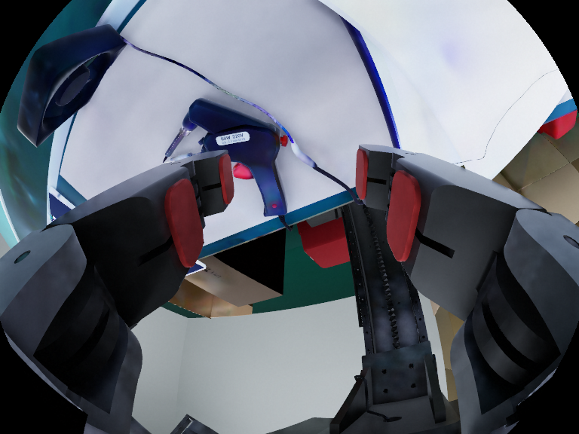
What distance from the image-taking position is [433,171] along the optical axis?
6.1cm

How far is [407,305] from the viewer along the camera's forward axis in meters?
0.408

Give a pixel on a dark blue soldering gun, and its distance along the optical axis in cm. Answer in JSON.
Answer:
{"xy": [249, 154], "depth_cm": 22.4}

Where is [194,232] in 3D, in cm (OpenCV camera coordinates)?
(-4.1, 0.7, 8.5)

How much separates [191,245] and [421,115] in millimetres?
255

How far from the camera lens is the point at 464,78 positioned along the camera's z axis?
5.61 inches

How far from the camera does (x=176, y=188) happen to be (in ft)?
0.231

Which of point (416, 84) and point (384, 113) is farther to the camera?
point (384, 113)

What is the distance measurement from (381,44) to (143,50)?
243mm

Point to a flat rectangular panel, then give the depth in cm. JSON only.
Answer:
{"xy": [350, 29], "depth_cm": 13.6}

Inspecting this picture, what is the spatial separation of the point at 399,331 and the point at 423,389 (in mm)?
155

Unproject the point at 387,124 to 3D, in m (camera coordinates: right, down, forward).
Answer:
(0.114, -0.108, 0.214)

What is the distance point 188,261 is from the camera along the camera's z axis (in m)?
0.076

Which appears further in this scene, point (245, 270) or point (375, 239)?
point (245, 270)

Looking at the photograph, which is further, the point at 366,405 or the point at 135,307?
the point at 366,405

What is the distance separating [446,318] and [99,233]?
45.69 inches

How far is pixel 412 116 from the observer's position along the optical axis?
0.193 metres

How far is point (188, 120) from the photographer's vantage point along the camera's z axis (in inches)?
7.58

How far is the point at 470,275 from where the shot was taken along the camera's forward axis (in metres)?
0.046
